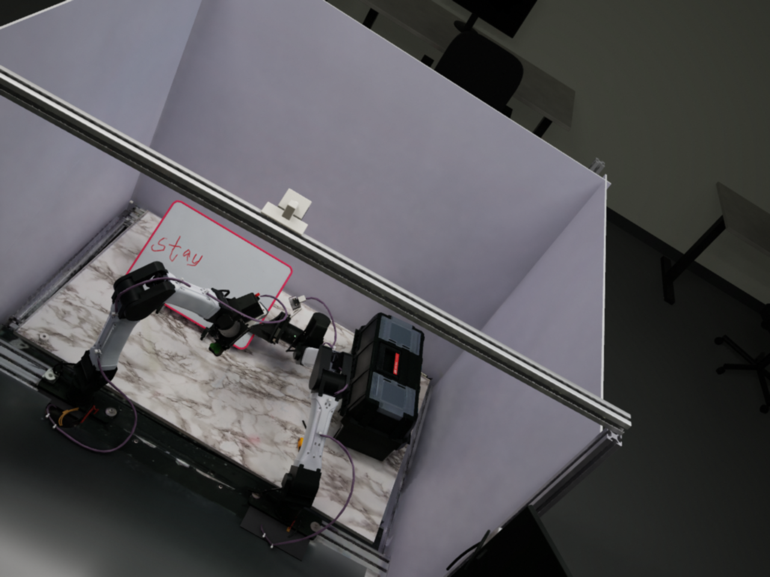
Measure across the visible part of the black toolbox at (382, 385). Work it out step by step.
True size ≈ 44.7 cm
Edge pixels: (369, 456), (396, 317)
Size in pixels = sqrt((396 - 369)^2 + (456 - 317)^2) = 142 px
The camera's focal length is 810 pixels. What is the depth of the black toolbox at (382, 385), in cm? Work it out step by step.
Depth = focal length * true size / size in pixels = 810 * 44.7 / 142 = 255.0 cm
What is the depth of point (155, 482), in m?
2.005
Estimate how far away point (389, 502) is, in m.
2.332
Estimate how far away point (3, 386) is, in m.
1.991
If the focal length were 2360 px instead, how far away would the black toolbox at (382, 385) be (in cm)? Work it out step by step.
Depth = focal length * true size / size in pixels = 2360 * 44.7 / 142 = 742.9 cm
